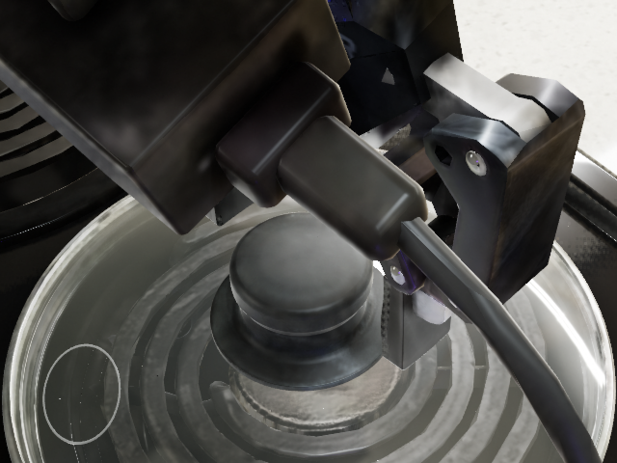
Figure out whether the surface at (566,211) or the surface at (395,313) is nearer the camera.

the surface at (395,313)

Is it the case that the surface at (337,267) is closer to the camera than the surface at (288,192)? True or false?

false

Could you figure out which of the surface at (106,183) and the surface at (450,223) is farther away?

the surface at (106,183)

